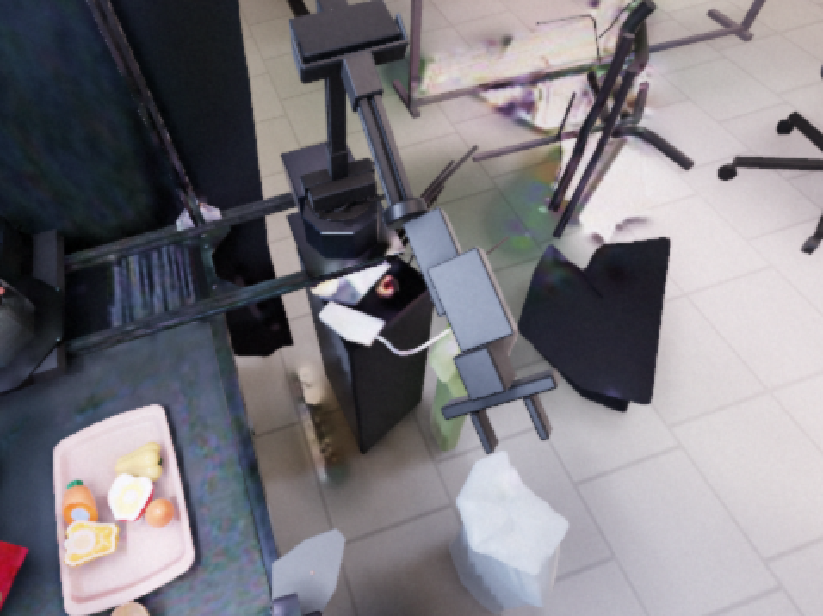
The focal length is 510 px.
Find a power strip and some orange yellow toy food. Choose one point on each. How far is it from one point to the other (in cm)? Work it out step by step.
Power strip: pixel (364, 327), depth ≈ 91.0 cm
Orange yellow toy food: pixel (90, 544), depth ≈ 58.5 cm
Offset in the image plane ≈ 40.4 cm
Depth offset = 91.0 - 58.5 = 32.5 cm
Total distance = sqrt(offset in the image plane^2 + depth offset^2) = sqrt(40.4^2 + 32.5^2) = 51.8 cm
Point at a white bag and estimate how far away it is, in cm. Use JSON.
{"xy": [489, 560], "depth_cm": 84.8}
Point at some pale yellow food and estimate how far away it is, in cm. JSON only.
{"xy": [150, 463], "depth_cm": 62.7}
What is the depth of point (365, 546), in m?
1.28
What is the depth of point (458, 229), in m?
1.82
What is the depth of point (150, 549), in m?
0.60
